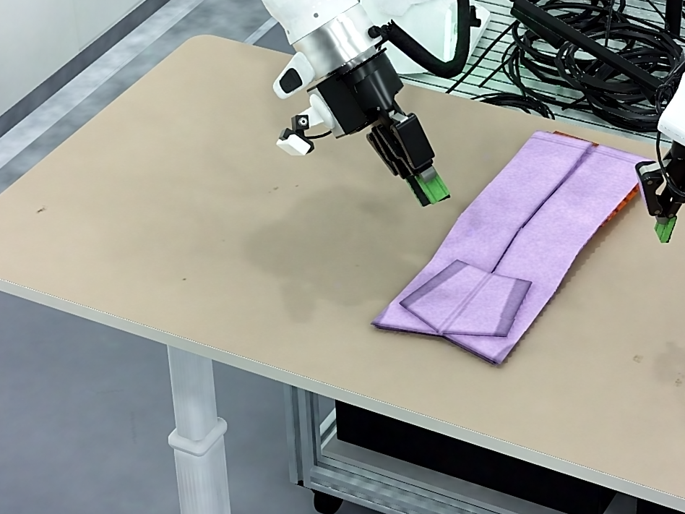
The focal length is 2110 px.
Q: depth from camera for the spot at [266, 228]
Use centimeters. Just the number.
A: 251
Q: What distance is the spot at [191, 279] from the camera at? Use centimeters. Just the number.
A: 243
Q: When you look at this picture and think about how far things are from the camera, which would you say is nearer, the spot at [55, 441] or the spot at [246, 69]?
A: spot at [246, 69]
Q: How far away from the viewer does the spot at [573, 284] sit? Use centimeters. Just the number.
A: 240
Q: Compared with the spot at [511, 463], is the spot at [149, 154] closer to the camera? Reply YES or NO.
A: YES
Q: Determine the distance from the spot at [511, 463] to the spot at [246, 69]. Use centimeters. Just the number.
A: 78
